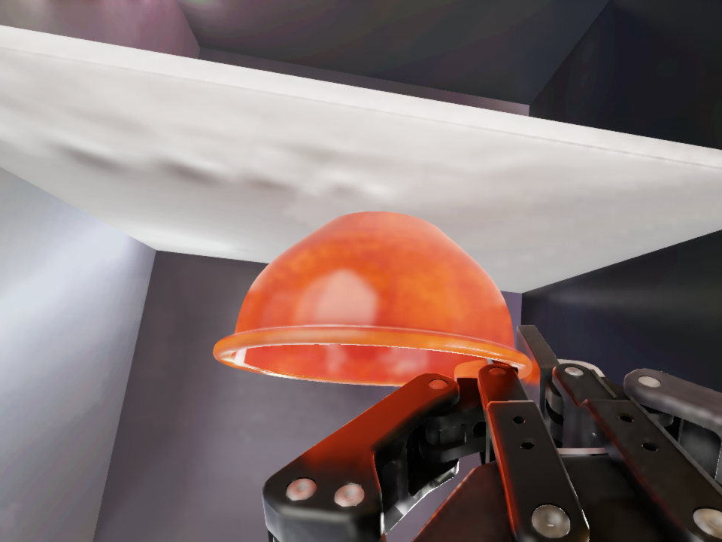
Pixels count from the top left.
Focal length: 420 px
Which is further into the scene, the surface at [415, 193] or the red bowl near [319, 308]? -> the surface at [415, 193]
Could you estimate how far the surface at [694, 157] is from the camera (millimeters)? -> 109 mm
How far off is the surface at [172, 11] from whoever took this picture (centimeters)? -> 31.8 cm
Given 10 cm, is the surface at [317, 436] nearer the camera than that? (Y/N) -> N
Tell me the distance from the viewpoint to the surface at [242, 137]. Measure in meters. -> 0.133 m
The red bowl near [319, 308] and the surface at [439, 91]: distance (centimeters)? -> 32.3 cm
